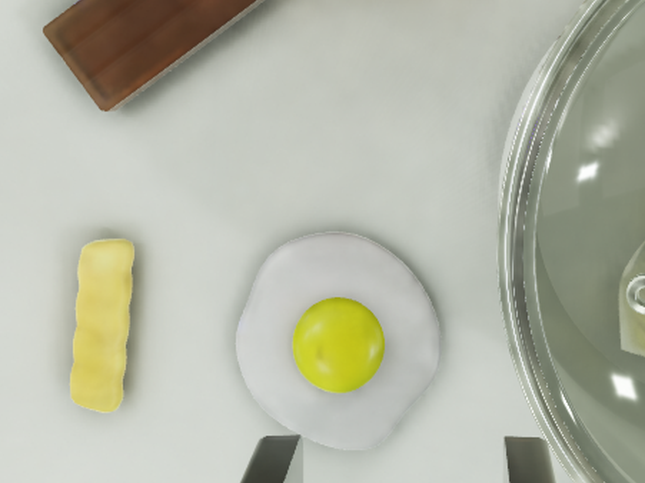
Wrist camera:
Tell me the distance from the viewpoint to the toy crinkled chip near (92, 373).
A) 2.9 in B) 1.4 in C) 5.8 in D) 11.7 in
D
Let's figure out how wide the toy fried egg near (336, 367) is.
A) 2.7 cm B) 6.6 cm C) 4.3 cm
B
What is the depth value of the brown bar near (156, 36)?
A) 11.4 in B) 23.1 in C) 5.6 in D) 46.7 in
A
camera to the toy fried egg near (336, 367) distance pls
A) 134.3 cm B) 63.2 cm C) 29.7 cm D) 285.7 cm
C
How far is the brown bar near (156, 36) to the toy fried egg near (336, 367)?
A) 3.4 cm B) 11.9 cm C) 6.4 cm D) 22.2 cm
B
